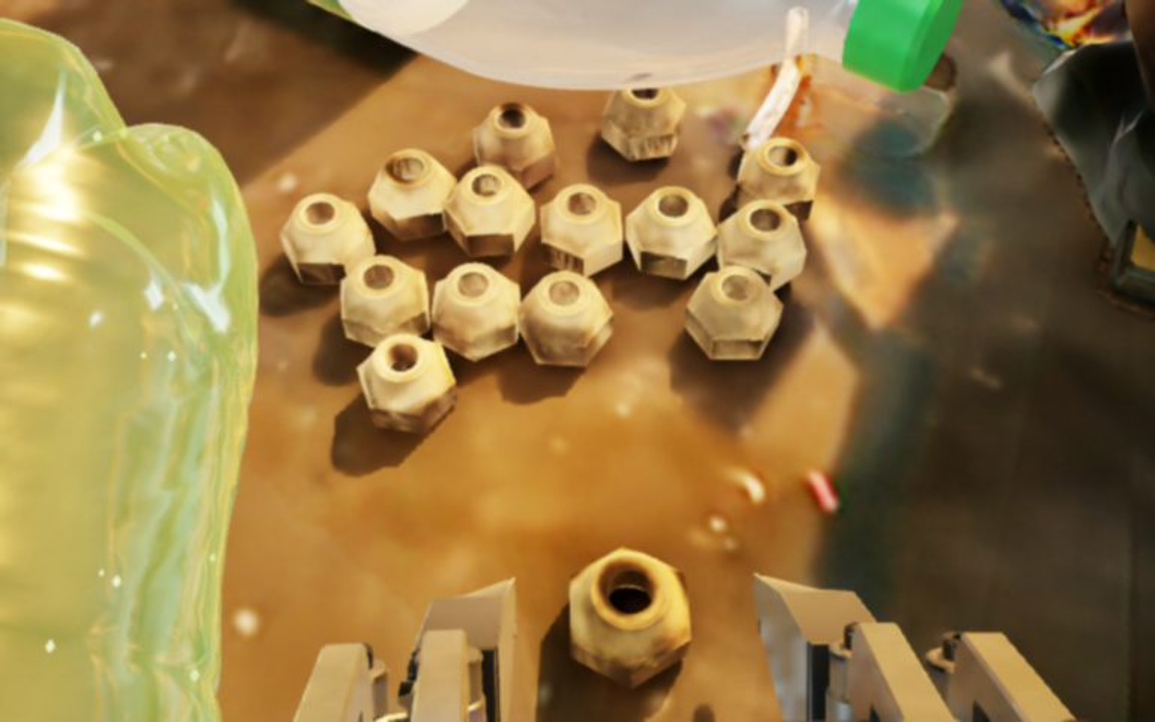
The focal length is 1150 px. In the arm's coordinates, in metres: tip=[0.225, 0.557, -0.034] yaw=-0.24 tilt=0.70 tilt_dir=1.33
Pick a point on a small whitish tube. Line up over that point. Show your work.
Small whitish tube: at (797, 65)
Where the gripper would land: (629, 618)
Error right in the image ≈ 0.054 m
Error up in the image ≈ 0.161 m
Image right, in the arm's axes = (cos(yaw), sin(yaw)) = (cos(-0.24), sin(-0.24)) = (0.971, -0.238)
Image up, in the arm's axes = (-sin(yaw), cos(yaw)) = (0.238, 0.971)
Move = error right × image right + error up × image up = 0.054 × (0.971, -0.238) + 0.161 × (0.238, 0.971) = (0.091, 0.143) m
Target = tip + move = (0.225, 0.557) + (0.091, 0.143) = (0.316, 0.700) m
Distance to move = √(0.091² + 0.143²) = 0.169 m
Already lined up (within 0.02 m)? 0.169 ≥ 0.02, so no
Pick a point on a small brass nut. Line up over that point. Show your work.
Small brass nut: at (755, 242)
Where the gripper would land: (629, 618)
Error right in the image ≈ 0.033 m
Error up in the image ≈ 0.088 m
Image right, in the arm's axes = (cos(yaw), sin(yaw)) = (cos(-0.24), sin(-0.24)) = (0.971, -0.238)
Image up, in the arm's axes = (-sin(yaw), cos(yaw)) = (0.238, 0.971)
Move = error right × image right + error up × image up = 0.033 × (0.971, -0.238) + 0.088 × (0.238, 0.971) = (0.053, 0.078) m
Target = tip + move = (0.225, 0.557) + (0.053, 0.078) = (0.278, 0.635) m
Distance to move = √(0.053² + 0.078²) = 0.094 m
Already lined up (within 0.02 m)? 0.094 ≥ 0.02, so no
